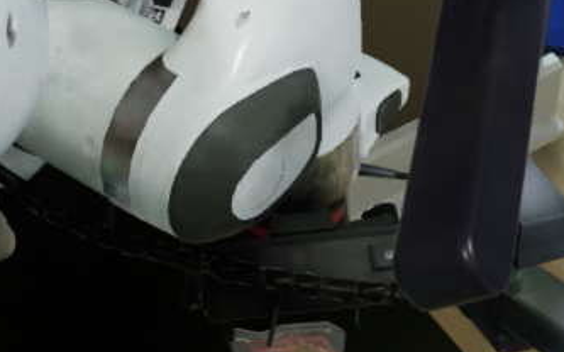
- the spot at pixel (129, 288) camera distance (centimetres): 112.5
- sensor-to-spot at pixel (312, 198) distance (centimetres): 82.8
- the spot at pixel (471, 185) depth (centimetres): 49.3
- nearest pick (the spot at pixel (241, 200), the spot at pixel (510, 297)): spot at pixel (510, 297)
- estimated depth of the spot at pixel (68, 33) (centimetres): 73.2
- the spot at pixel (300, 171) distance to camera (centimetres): 75.3
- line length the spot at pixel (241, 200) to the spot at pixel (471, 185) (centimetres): 23.9
